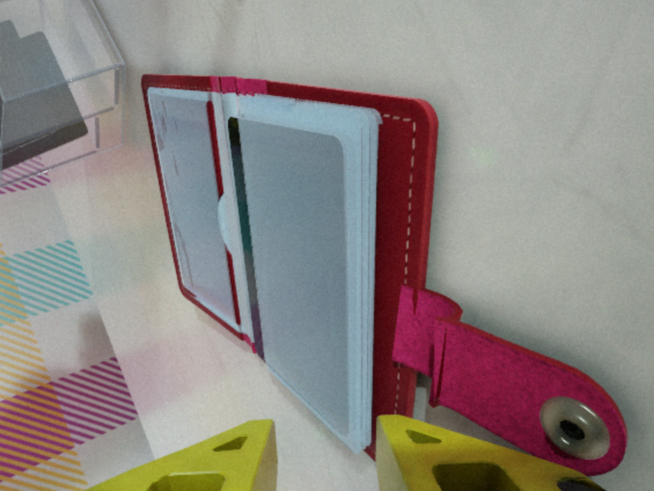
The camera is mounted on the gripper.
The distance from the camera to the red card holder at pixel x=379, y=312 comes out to 11.2 centimetres.
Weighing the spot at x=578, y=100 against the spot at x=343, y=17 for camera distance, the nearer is the spot at x=578, y=100.
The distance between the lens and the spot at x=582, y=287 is 7.4 centimetres.
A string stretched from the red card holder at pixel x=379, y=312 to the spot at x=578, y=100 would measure 6.3 centimetres.
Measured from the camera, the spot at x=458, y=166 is 8.6 centimetres away.
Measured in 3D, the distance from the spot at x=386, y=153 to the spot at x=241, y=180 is 5.7 centimetres.
